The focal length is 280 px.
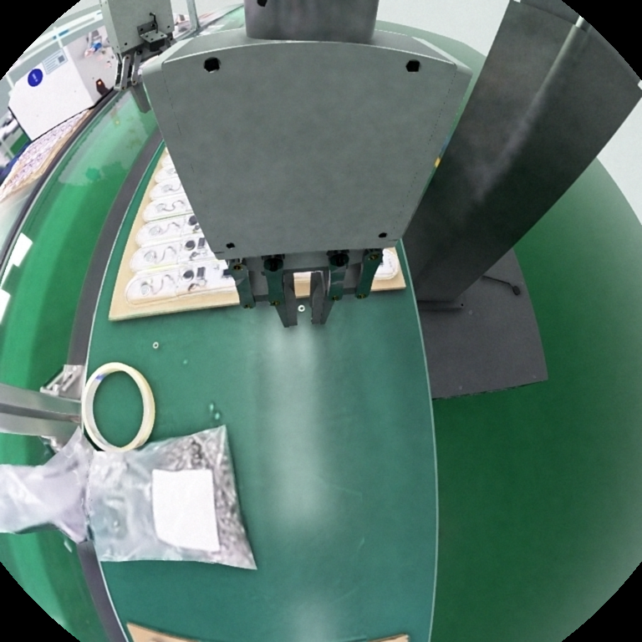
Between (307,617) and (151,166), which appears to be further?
(151,166)

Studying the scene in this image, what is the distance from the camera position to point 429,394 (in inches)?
9.41

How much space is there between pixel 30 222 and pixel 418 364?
740 mm

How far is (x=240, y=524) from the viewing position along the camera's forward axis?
0.181 metres

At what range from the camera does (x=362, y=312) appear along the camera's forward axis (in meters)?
0.264

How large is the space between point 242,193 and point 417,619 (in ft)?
1.246

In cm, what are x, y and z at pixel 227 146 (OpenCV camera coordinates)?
(-2.8, -5.3, 6.9)

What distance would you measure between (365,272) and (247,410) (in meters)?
0.153

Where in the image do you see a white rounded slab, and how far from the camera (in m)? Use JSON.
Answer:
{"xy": [201, 249], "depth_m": 0.254}

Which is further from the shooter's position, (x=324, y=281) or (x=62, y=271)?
(x=62, y=271)

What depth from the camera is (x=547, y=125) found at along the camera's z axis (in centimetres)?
16.3

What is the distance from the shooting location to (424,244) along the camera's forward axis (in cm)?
46.5

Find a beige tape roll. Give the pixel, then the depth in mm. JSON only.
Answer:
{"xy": [98, 375], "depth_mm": 210}

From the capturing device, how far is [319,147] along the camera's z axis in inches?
2.93

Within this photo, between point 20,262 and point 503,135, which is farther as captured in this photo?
point 20,262

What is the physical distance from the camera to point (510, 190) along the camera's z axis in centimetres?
26.2

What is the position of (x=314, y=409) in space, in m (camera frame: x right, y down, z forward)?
(-0.005, 0.076, 0.229)

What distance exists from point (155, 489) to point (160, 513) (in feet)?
0.069

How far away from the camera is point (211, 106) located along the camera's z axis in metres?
0.055
